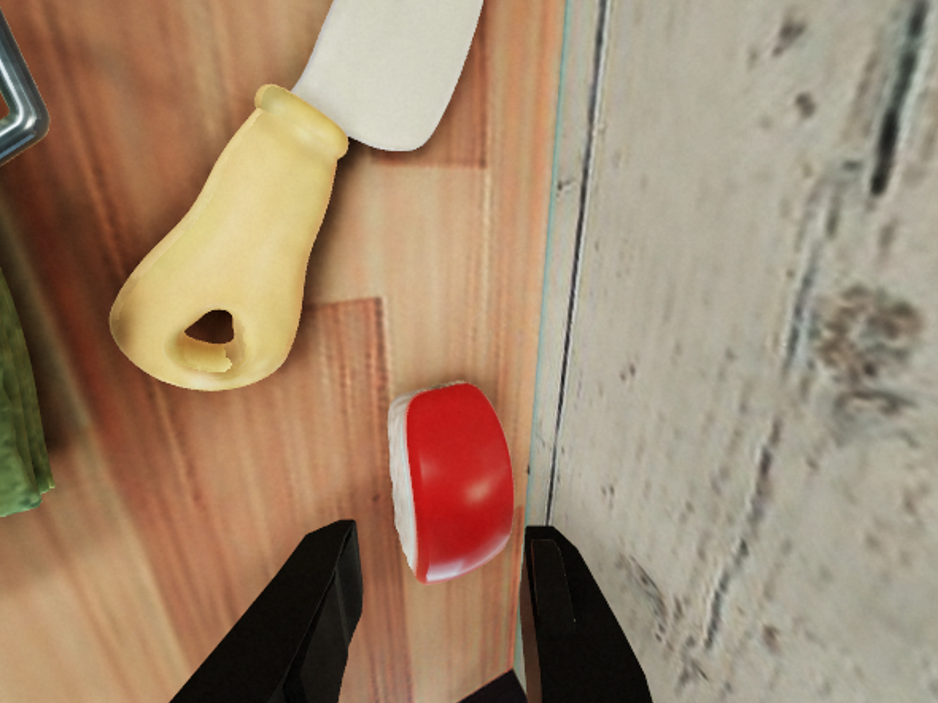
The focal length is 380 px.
[INFO] Own-frame vertical fingertip shift toward the spot at pixel (534, 282): up
[INFO] end effector centering move for the yellow handled knife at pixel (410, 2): left: 0.4 centimeters, up: 11.7 centimeters
[INFO] the spot at pixel (534, 282) observed depth: 11.4 centimeters
[INFO] the spot at pixel (313, 380) alignment move from the tool axis: left: 3.1 centimeters, up: 3.9 centimeters
